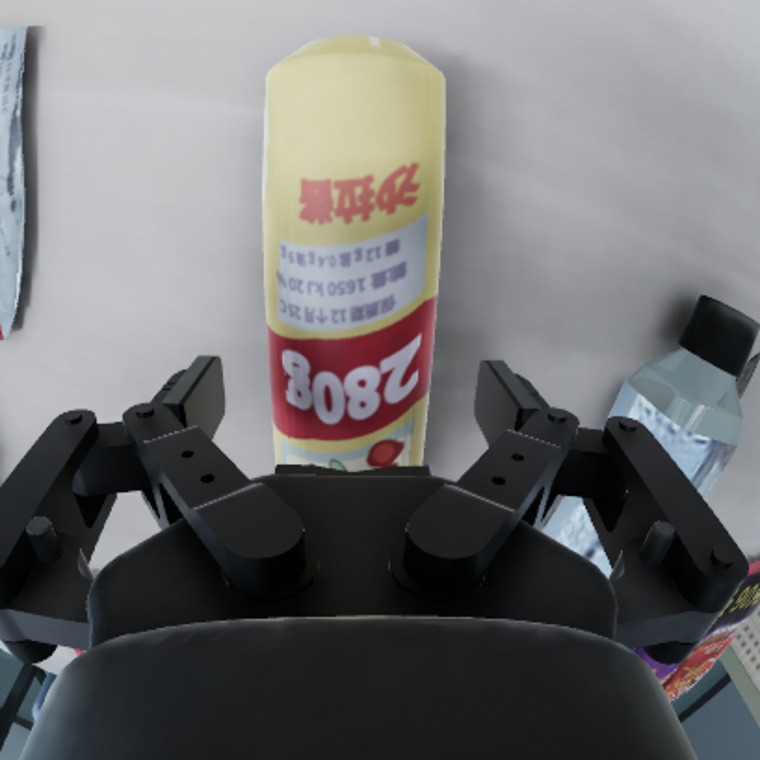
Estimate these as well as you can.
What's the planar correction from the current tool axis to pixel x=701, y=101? Move 16.5 cm to the right and 11.8 cm up.
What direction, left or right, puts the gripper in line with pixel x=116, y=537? I'm going with left.
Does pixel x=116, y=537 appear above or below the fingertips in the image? Pixel x=116, y=537 appears below the fingertips in the image.
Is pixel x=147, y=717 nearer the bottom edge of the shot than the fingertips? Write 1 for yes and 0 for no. 1.
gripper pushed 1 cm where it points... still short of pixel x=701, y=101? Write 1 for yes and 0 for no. 1
